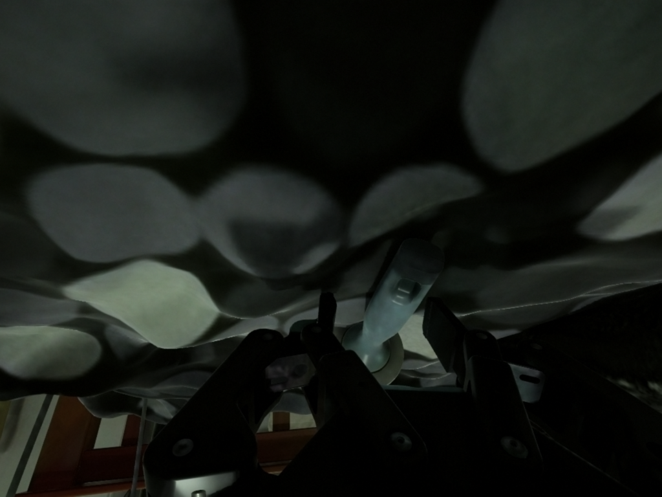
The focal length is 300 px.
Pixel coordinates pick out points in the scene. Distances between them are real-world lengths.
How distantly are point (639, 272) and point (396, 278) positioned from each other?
0.13 m

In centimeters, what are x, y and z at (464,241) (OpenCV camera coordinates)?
(6.8, -0.4, 15.0)

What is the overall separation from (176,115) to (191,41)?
0.057 feet

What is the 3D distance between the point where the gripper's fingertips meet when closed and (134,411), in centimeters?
59.5

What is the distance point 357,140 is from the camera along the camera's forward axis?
90mm

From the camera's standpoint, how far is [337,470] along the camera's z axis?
65 millimetres

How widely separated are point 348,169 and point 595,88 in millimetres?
67

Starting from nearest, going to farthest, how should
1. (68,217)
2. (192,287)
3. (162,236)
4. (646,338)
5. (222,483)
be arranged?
(222,483) → (68,217) → (162,236) → (192,287) → (646,338)

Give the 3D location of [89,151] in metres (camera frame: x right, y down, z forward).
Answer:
(-0.059, -0.024, 0.073)

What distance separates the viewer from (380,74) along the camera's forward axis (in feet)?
0.27

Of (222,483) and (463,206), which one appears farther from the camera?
(463,206)

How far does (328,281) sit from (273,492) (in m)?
0.10

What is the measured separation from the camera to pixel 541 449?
0.239 ft

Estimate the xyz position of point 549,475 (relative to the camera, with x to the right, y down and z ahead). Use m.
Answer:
(0.049, 0.051, 0.067)

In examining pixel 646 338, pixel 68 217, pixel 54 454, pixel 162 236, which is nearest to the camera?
pixel 68 217

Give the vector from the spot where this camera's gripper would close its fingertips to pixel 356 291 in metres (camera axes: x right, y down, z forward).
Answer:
(-0.011, -0.007, 0.017)

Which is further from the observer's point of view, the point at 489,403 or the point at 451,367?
the point at 451,367

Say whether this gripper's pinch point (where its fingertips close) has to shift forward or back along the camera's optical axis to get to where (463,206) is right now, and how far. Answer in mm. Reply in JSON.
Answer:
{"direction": "back", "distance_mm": 49}

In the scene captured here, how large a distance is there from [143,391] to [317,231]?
40.6cm

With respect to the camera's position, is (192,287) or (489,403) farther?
(192,287)

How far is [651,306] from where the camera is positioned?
7.70 inches

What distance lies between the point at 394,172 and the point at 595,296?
8.70 inches

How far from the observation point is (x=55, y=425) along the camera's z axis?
0.59m

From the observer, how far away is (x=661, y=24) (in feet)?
0.21

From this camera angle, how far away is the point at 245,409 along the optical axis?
0.09m

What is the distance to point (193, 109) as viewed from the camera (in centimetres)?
7.3

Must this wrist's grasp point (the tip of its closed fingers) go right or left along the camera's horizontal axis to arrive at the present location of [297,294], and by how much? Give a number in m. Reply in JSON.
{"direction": "left", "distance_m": 0.044}
